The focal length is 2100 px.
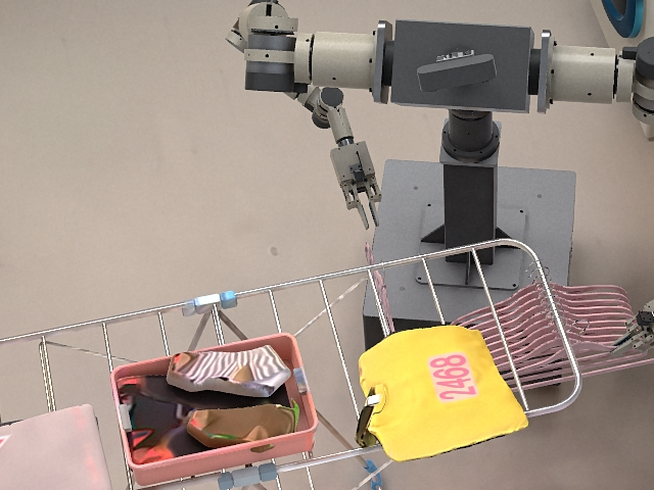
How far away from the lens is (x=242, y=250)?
567.9 centimetres

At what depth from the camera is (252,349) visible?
431.7cm

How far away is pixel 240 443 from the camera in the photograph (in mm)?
4193

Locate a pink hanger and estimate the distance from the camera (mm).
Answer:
(620, 368), 4526 mm

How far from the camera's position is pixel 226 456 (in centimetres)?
419.9

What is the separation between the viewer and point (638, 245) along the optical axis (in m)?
5.61

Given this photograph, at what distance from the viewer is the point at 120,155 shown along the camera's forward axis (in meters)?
5.91

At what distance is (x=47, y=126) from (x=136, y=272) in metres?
0.61

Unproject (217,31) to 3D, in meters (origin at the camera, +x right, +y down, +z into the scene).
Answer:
(-0.323, -0.630, 6.190)

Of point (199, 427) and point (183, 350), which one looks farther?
point (183, 350)

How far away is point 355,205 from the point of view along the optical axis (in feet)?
15.46

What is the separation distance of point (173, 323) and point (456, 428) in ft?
4.80

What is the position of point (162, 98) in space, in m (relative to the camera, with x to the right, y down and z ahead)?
(-0.470, -0.421, 6.037)

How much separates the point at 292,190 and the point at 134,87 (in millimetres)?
616

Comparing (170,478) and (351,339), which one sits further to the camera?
(351,339)

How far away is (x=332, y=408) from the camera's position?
5.35 metres

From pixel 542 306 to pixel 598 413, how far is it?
0.83 metres

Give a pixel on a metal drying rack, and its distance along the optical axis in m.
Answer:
(226, 298), 4.503 m
